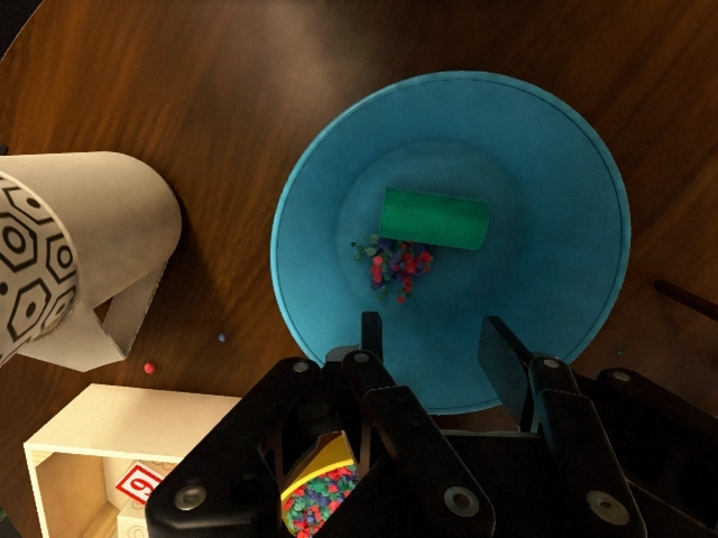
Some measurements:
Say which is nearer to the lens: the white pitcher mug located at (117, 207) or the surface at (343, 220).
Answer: The white pitcher mug located at (117, 207).
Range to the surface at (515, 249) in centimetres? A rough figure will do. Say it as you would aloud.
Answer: Twenty-five centimetres.
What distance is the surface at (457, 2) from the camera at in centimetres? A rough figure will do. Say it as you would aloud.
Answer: Twenty-two centimetres.
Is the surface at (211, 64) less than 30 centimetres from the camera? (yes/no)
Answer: Yes.
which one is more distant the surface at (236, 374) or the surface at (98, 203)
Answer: The surface at (236, 374).
